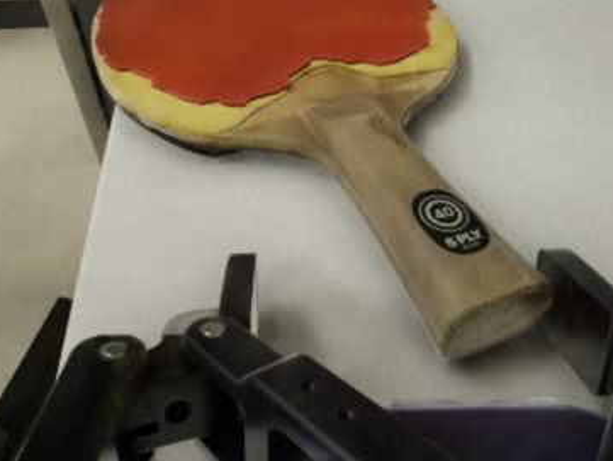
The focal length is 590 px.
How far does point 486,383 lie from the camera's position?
0.510ft

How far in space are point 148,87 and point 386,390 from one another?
139 mm

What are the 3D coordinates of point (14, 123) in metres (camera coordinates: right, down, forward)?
(-0.786, -0.288, 1.549)

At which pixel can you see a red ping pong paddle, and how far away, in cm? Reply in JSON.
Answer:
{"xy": [347, 51], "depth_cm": 23.2}

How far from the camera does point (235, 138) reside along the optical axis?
200 millimetres

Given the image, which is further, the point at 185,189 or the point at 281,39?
the point at 281,39

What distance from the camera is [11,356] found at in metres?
1.10

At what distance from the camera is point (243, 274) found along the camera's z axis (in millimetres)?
145

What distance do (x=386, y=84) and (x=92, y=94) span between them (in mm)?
1069

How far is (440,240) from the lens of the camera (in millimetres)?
156

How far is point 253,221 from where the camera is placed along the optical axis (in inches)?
7.51

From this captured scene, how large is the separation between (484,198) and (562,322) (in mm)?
59

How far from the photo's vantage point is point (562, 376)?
157 mm

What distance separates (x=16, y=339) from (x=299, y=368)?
46.89 inches

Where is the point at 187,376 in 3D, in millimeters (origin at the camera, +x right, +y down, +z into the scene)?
(-23, 28, 111)

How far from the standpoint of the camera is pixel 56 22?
1.03m

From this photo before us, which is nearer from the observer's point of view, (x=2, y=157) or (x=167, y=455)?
(x=167, y=455)

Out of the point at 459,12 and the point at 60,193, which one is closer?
the point at 459,12
